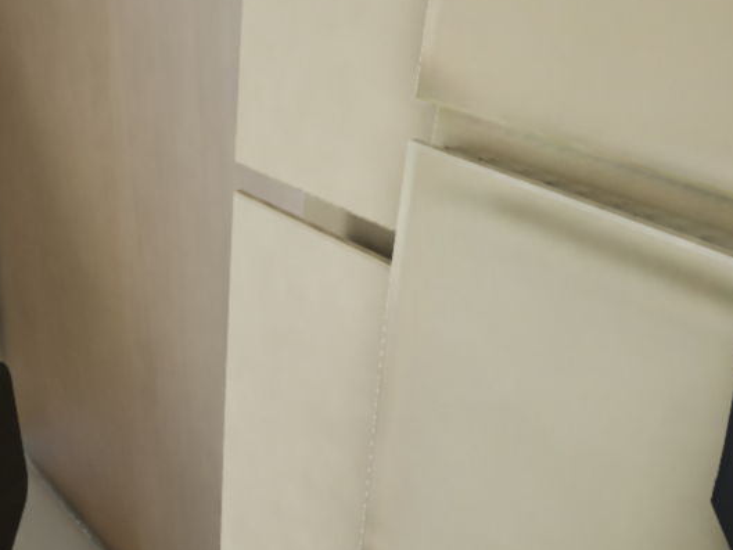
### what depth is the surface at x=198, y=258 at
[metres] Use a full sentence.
In this image, the depth of the surface at x=198, y=258 is roughly 0.304 m.

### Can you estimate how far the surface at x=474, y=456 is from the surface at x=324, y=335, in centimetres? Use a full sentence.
In the real scene, the surface at x=324, y=335 and the surface at x=474, y=456 are separated by 3.7 cm, point to point.

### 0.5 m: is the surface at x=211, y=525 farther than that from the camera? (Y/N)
N

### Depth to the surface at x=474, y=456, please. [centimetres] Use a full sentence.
The z-distance from the camera to the surface at x=474, y=456 is 9.5 cm.

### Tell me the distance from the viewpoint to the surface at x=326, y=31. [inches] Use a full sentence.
The distance from the camera to the surface at x=326, y=31 is 4.3 in.

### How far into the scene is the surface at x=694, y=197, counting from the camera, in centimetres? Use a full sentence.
Along the camera's viewing axis, the surface at x=694, y=197 is 7.5 cm out.

